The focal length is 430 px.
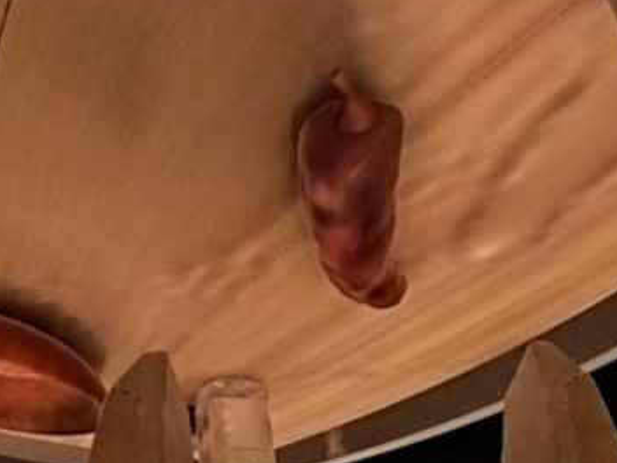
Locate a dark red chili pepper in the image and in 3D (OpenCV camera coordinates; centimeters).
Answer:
(351,190), at (1.4, -1.3, 14.0)

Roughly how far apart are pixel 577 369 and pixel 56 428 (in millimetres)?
409

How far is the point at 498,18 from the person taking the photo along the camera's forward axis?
130mm

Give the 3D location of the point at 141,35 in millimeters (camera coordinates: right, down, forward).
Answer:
(-54, -64, 124)

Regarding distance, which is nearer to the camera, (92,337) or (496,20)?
(496,20)

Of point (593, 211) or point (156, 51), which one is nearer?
point (156, 51)

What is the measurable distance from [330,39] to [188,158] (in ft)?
0.24

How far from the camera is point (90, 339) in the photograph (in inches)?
11.13

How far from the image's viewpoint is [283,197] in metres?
0.19

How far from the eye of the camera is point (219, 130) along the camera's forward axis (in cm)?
16.0

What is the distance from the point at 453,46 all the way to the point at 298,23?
0.06 meters

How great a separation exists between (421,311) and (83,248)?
226 millimetres

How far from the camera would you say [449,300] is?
0.963 ft

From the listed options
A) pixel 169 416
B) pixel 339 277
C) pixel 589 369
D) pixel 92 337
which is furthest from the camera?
pixel 589 369

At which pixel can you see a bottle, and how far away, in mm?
(235,420), 336 mm

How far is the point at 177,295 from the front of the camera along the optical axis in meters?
0.25

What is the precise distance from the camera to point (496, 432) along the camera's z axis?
2.873 feet

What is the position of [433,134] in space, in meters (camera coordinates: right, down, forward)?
(0.051, -0.041, 0.172)

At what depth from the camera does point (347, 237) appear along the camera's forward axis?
16.0cm
